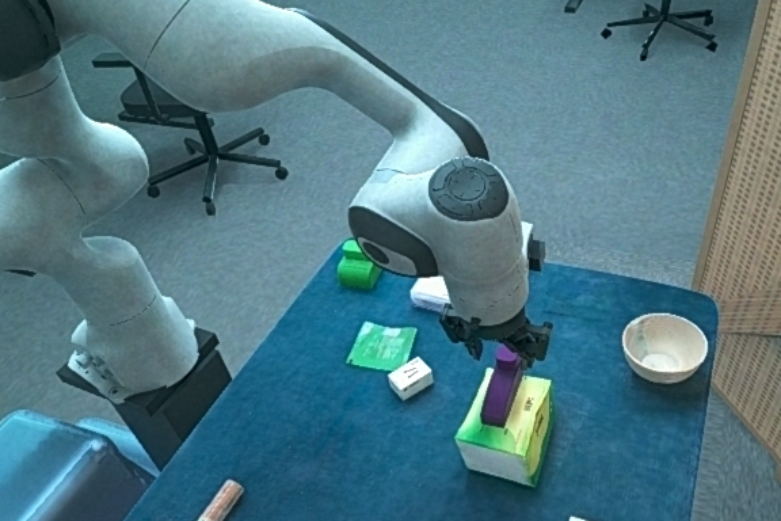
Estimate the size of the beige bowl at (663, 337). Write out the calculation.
True size ~ 11.9 cm
Opposite edges: (624, 348), (707, 348)
Apparent size = 707 - 624 = 83 px
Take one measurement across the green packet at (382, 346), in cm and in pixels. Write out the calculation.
True size ~ 9.8 cm
Opposite edges: (355, 341), (410, 351)
Apparent size = sqrt((410 - 355)**2 + (351 - 341)**2) = 56 px
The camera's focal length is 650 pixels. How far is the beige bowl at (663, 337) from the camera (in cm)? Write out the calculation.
Distance from the camera = focal length * true size / apparent size = 650 * 11.9 / 83 = 93.2 cm
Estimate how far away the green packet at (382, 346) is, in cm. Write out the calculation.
Distance from the camera = focal length * true size / apparent size = 650 * 9.8 / 56 = 113.8 cm
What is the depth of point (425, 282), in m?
1.139
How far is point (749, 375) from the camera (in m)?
1.659
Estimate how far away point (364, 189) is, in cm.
63.9
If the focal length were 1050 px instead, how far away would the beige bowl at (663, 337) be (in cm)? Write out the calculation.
Distance from the camera = focal length * true size / apparent size = 1050 * 11.9 / 83 = 150.5 cm
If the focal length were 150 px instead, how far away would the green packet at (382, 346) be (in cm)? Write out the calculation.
Distance from the camera = focal length * true size / apparent size = 150 * 9.8 / 56 = 26.2 cm
